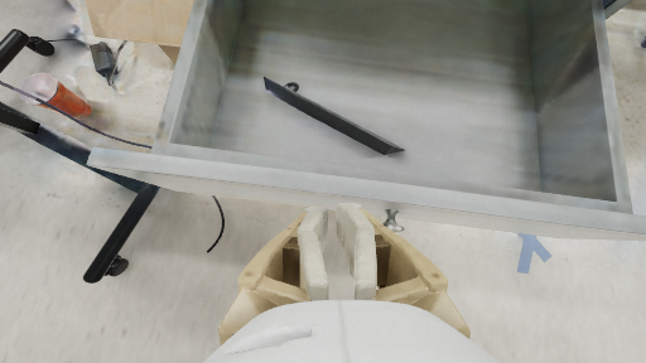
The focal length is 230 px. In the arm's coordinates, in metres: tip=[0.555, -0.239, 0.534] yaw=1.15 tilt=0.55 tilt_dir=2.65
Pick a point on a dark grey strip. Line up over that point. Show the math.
Dark grey strip: at (323, 116)
Spot straight below the gripper: (317, 225)
Error right in the picture ≈ 0.000 m
Error up in the picture ≈ 0.151 m
Picture right, in the arm's axes = (cos(yaw), sin(yaw)) = (cos(1.15), sin(1.15)) = (0.408, 0.913)
Picture up, in the arm's axes = (-sin(yaw), cos(yaw)) = (-0.913, 0.408)
Move = error right * picture right + error up * picture up = 0.000 * (0.408, 0.913) + 0.151 * (-0.913, 0.408) = (-0.138, 0.062) m
New position = tip + move = (0.555, -0.239) + (-0.138, 0.062) = (0.417, -0.177) m
Distance to move = sqrt((-0.138)^2 + 0.062^2) = 0.151 m
Lined up already (within 0.02 m)? 0.151 >= 0.02, so no
